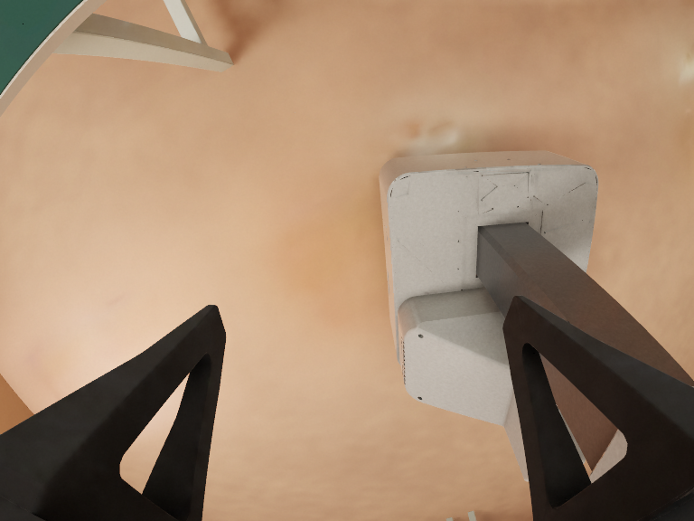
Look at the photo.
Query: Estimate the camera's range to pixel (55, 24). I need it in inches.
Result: Roughly 5.8 inches.
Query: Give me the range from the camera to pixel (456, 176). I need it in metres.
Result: Roughly 0.677 metres.
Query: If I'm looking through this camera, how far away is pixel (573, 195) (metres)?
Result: Roughly 0.686 metres.
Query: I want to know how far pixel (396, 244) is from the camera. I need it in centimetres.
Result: Roughly 73.8 centimetres.
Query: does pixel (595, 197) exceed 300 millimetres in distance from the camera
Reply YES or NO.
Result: YES.
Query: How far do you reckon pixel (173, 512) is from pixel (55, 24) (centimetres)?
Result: Roughly 27.8 centimetres.
